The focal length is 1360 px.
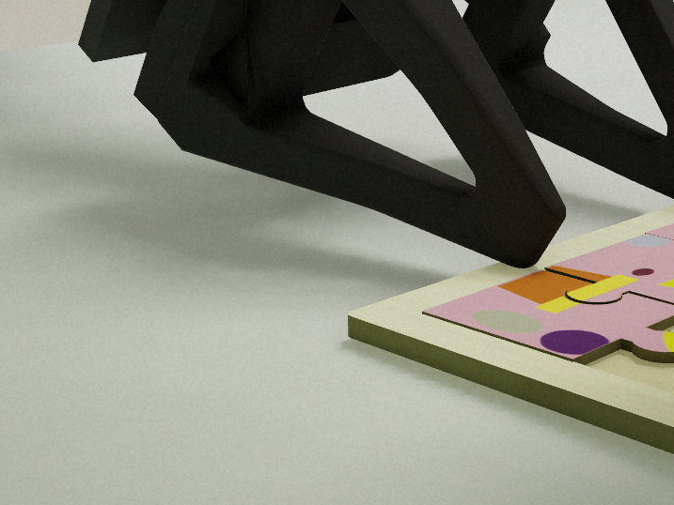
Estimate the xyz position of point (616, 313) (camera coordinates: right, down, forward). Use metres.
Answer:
(0.043, 0.009, 0.209)

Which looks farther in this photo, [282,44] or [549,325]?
[282,44]

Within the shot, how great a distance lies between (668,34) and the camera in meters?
0.27

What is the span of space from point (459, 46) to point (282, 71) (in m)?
0.04

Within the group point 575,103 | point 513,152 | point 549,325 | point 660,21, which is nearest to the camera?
point 549,325

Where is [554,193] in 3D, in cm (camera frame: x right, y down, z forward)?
(3.6, -1.0, 22.6)

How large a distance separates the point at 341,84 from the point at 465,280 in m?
0.09

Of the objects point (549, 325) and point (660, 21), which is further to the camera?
point (660, 21)

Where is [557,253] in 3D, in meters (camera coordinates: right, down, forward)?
(0.039, 0.000, 0.241)

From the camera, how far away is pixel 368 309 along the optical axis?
21.4 cm

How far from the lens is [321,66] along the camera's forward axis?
0.29 meters

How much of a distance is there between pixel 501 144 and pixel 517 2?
0.265 ft

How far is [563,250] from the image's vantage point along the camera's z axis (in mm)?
243

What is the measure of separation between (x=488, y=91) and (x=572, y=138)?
70 mm

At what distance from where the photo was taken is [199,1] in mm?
246

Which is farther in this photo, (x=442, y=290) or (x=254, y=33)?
(x=254, y=33)

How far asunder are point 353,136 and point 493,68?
2.52 inches

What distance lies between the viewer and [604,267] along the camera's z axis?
0.23m

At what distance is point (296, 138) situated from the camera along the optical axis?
25.1 centimetres

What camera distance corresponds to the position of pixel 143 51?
0.28 metres

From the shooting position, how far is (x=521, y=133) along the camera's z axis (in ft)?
0.75

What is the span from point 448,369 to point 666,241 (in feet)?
0.22

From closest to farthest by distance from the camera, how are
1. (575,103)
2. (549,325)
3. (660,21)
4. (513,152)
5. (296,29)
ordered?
(549,325) → (513,152) → (296,29) → (660,21) → (575,103)
